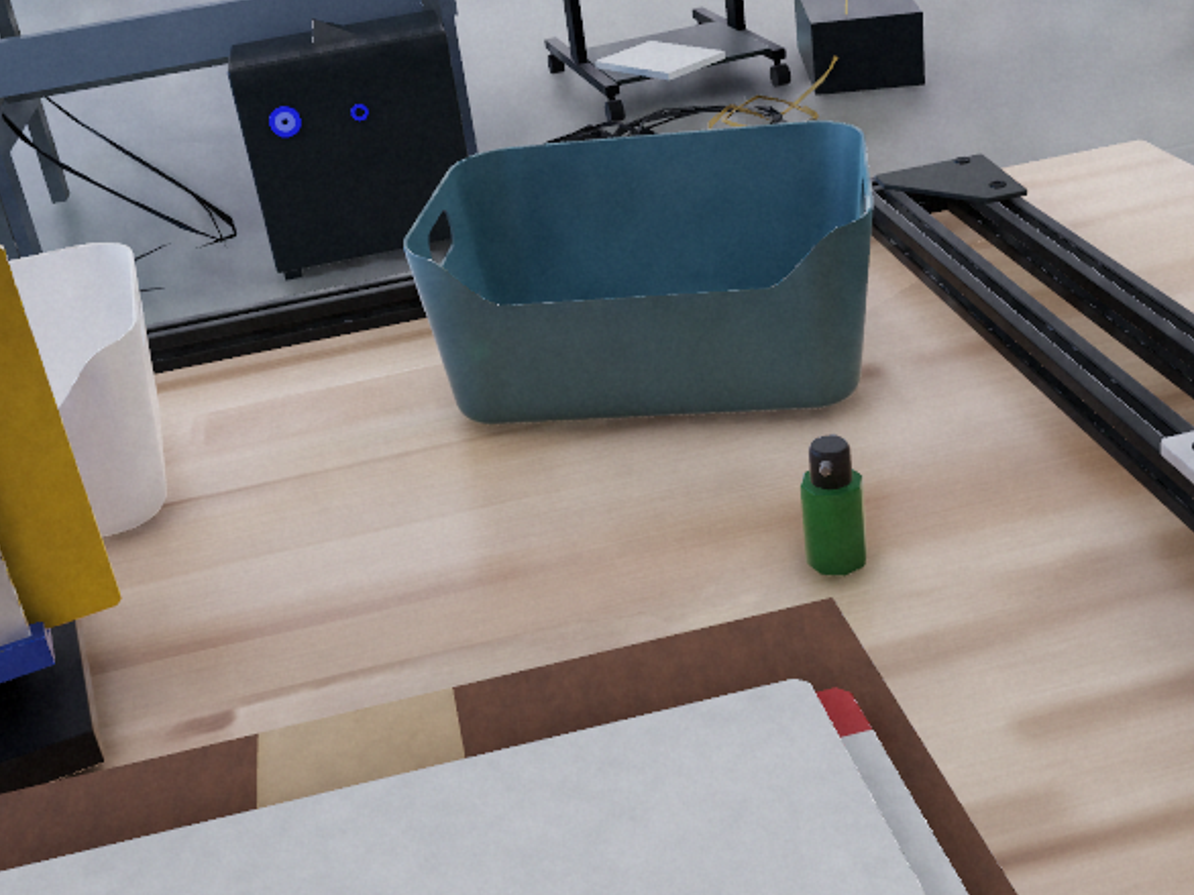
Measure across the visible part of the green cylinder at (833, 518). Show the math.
True span ≈ 4.9 cm
Opposite edges: (829, 436), (837, 574)
Span in pixels = √((837 - 829)² + (574 - 436)²) = 138 px
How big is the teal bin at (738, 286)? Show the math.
True span ≈ 18.1 cm
Opposite edges: (419, 298), (869, 259)
Span in pixels = √((869 - 419)² + (298 - 259)²) = 452 px
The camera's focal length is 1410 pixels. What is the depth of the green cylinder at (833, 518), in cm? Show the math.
Depth = focal length · true span / span in pixels = 1410 · 4.9 / 138 = 50.1 cm
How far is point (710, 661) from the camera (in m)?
0.258
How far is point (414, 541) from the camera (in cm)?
54.0
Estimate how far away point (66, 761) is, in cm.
44.2
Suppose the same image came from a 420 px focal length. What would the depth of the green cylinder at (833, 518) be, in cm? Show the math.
Depth = focal length · true span / span in pixels = 420 · 4.9 / 138 = 14.9 cm
